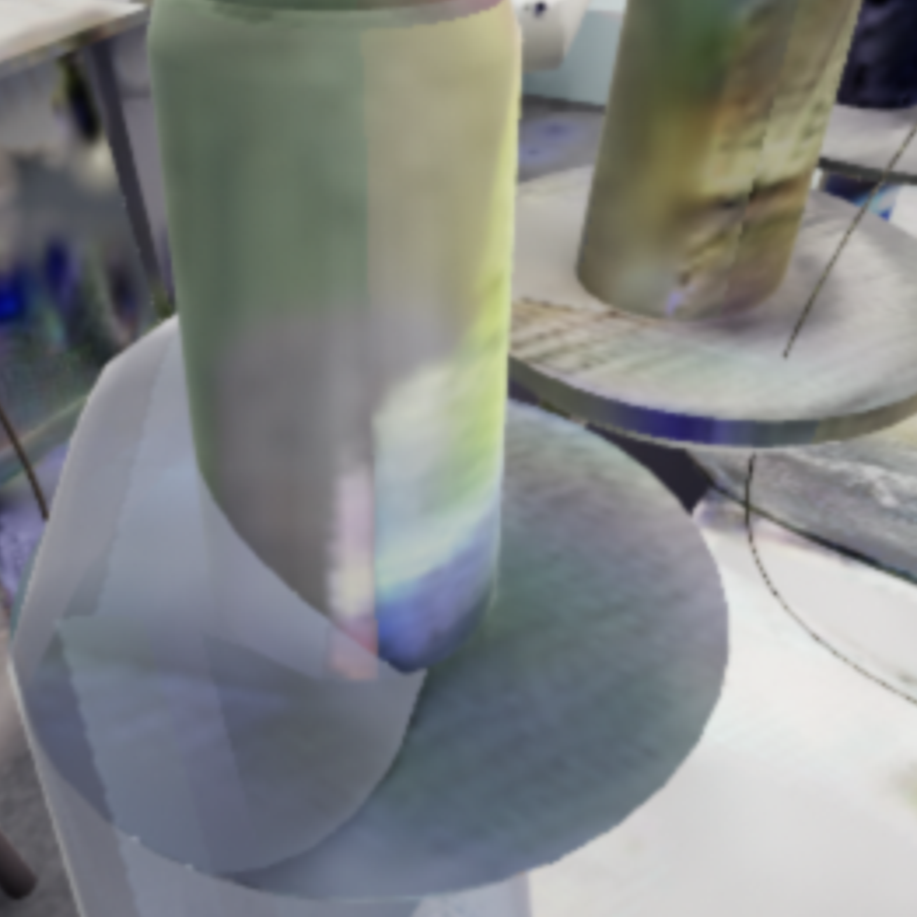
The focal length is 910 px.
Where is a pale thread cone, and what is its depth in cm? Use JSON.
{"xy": [285, 33], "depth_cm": 8.6}
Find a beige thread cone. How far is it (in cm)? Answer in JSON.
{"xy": [743, 1], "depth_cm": 18.1}
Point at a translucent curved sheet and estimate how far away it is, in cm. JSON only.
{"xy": [358, 848], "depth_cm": 13.6}
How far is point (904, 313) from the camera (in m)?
0.228
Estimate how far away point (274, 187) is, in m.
0.095
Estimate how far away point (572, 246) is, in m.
0.260
